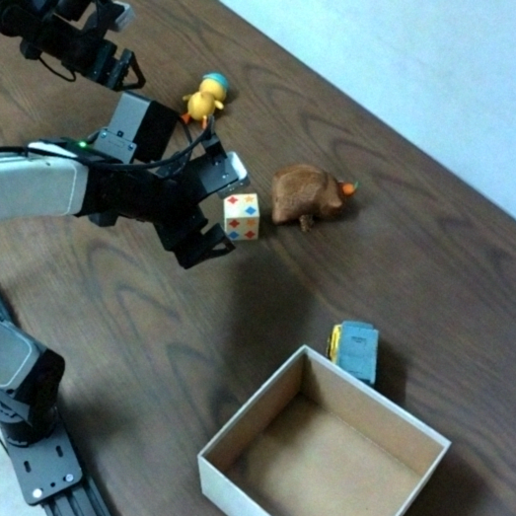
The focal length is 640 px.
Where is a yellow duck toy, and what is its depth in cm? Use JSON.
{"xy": [212, 88], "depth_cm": 117.7}
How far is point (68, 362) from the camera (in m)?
0.866
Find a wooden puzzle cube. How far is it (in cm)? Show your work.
Position in the image: (246, 228)
Endpoints: (241, 194), (242, 239)
Span in the image = √((242 − 241)² + (239 − 194)²) = 45 px
Real span ≈ 6.9 cm
Depth = focal length × real span ÷ span in the image = 640 × 6.9 ÷ 45 = 98.1 cm
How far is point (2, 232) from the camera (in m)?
1.035
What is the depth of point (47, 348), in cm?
67.0
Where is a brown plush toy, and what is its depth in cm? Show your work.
Position in the image: (293, 188)
Endpoints: (271, 187), (342, 210)
Span in the image = √((342 − 271)² + (210 − 187)²) = 75 px
Real span ≈ 11.3 cm
Depth = focal length × real span ÷ span in the image = 640 × 11.3 ÷ 75 = 96.4 cm
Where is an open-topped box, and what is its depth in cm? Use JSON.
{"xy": [302, 434], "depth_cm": 77.2}
